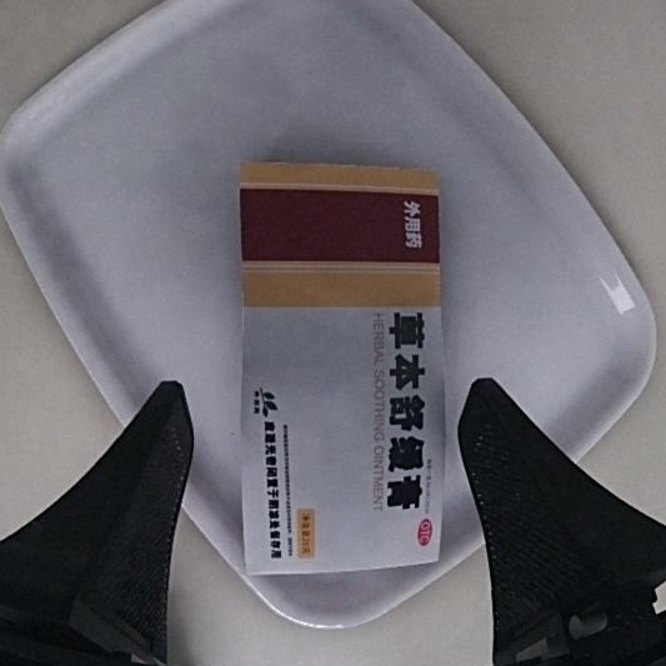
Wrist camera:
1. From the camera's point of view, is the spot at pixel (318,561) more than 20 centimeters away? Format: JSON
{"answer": false}
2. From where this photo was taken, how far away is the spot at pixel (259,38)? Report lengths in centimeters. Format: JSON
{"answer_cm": 16.1}
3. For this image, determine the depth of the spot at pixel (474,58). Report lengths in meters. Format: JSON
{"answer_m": 0.171}
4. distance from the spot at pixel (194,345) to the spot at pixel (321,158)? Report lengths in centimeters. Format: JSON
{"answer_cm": 8.5}
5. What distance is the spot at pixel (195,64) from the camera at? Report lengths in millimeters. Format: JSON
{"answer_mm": 159}
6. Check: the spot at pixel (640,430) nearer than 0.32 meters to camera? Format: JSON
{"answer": true}
